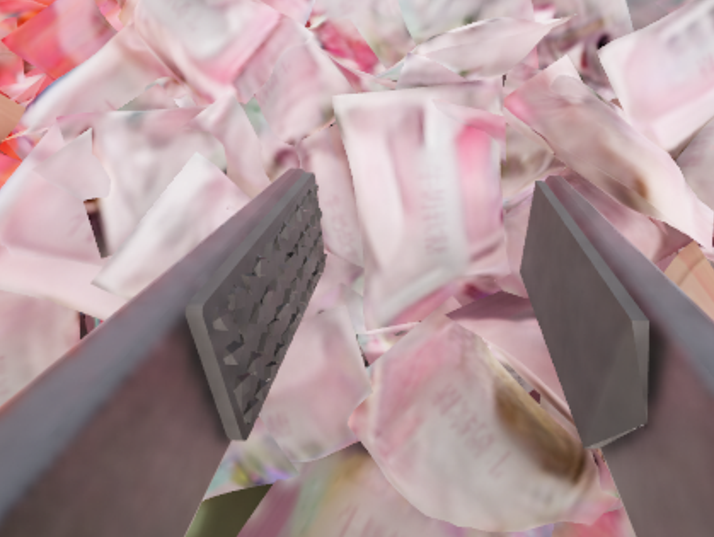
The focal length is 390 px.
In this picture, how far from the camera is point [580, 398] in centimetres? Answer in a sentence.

It's roughly 5.4 centimeters from the lens.

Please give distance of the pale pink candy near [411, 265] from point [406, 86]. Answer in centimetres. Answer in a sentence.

I get 4.9 centimeters.

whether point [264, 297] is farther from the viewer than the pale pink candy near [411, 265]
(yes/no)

no

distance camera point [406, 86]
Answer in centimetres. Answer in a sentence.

It's about 10.3 centimeters away.

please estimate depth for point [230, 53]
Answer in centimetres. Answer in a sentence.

That's 12.6 centimeters.

